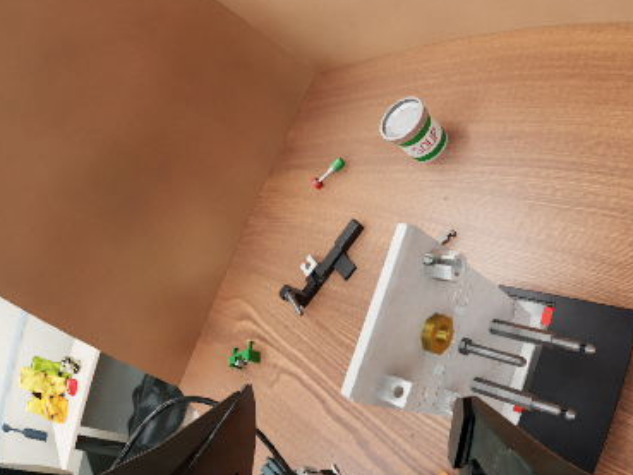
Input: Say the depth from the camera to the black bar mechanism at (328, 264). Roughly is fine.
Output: 26 inches
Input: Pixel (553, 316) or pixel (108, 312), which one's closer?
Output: Pixel (553, 316)
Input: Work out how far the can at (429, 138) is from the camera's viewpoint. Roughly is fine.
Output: 23 inches
